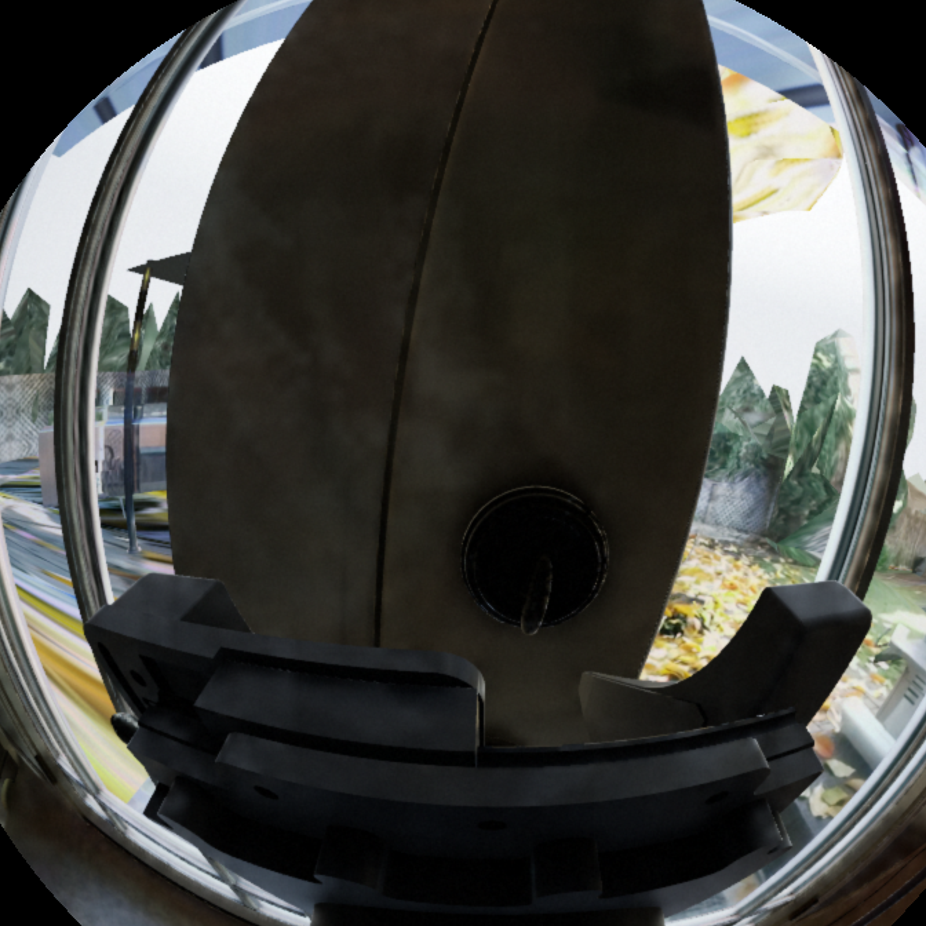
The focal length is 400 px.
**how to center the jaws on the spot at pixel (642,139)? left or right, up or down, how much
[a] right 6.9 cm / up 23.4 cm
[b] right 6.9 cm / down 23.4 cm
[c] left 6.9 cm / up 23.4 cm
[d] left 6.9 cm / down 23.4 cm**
a

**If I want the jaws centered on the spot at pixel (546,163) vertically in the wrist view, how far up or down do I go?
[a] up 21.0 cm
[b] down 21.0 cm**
a

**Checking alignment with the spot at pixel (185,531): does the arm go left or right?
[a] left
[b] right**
a

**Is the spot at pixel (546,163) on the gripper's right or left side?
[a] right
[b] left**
a

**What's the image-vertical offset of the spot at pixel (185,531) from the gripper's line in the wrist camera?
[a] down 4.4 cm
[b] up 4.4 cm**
b

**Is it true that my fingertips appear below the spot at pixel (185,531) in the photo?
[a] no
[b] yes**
b

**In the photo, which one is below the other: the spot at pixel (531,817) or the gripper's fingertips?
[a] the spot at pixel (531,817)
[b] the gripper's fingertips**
a

